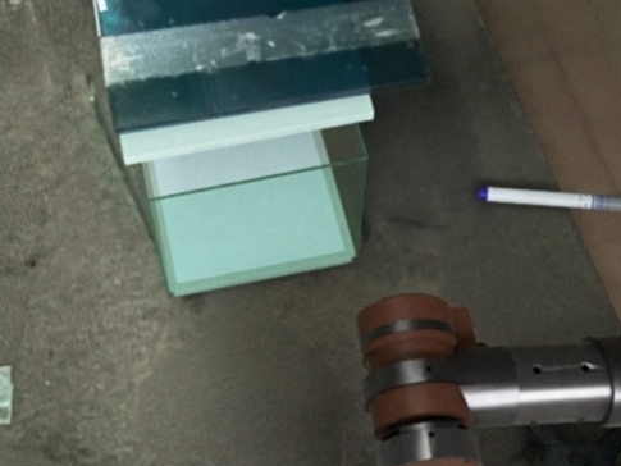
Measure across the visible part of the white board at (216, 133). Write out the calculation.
Actual size ≈ 20.0 cm
Edge pixels: (121, 150), (372, 108)
Apparent size = √((372 - 121)² + (150 - 108)²) = 254 px
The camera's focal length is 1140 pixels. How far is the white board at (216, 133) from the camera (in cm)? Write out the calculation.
Distance from the camera = focal length × actual size / apparent size = 1140 × 20.0 / 254 = 89.8 cm
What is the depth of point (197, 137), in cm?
89.5
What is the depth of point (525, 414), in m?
0.641
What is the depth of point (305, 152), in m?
1.092
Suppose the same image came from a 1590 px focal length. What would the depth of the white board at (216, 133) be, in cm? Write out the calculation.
Distance from the camera = focal length × actual size / apparent size = 1590 × 20.0 / 254 = 125.2 cm
